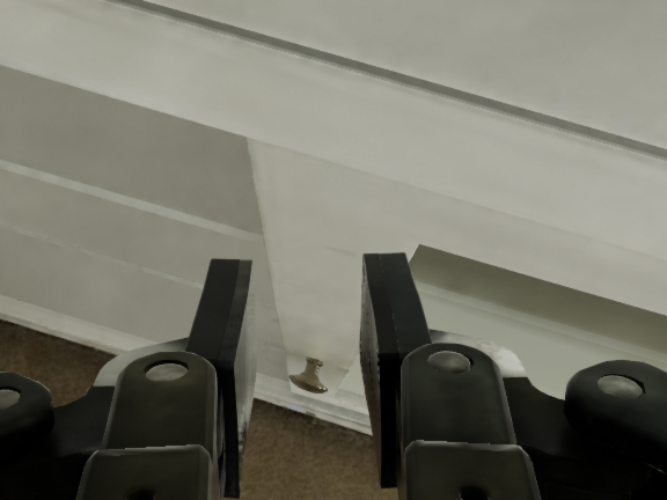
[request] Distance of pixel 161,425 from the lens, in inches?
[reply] Approximately 3.8 in.
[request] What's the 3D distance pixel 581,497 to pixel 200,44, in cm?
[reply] About 11.4 cm, straight-line.
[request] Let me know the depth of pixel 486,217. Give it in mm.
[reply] It's about 233 mm away.
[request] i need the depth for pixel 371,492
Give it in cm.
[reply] 123.6 cm from the camera.
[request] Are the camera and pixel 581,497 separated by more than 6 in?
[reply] no
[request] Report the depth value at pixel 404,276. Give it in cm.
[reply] Close to 13.9 cm.
